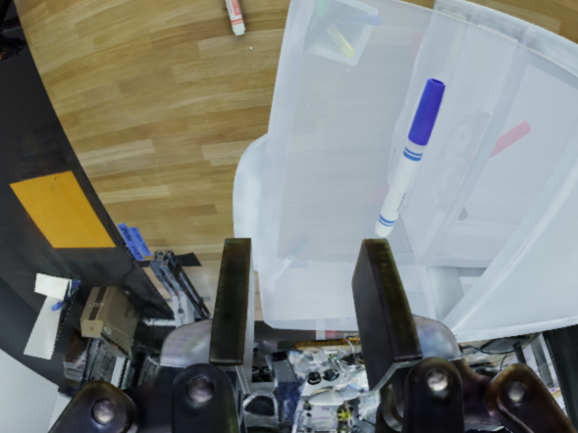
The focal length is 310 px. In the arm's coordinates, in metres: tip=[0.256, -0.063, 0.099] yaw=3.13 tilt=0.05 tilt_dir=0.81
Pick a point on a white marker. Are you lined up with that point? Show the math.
White marker: pixel (235, 13)
Going straight down, the gripper lands at: (297, 92)
Gap right in the picture: about -0.069 m
Gap up in the picture: about 0.030 m
Picture right, in the arm's axes = (cos(yaw), sin(yaw)) = (cos(3.13), sin(3.13)) = (-1.000, 0.012)
Picture up, in the arm's axes = (-sin(yaw), cos(yaw)) = (-0.012, -1.000)
Move = gap right * picture right + gap up * picture up = -0.069 * (-1.000, 0.012) + 0.030 * (-0.012, -1.000) = (0.069, -0.031) m
New position = tip + move = (0.256, -0.063) + (0.069, -0.031) = (0.325, -0.094) m
Length of the move = sqrt(0.069^2 + (-0.031)^2) = 0.076 m
Lined up (within 0.02 m)? 0.076 >= 0.02, so no
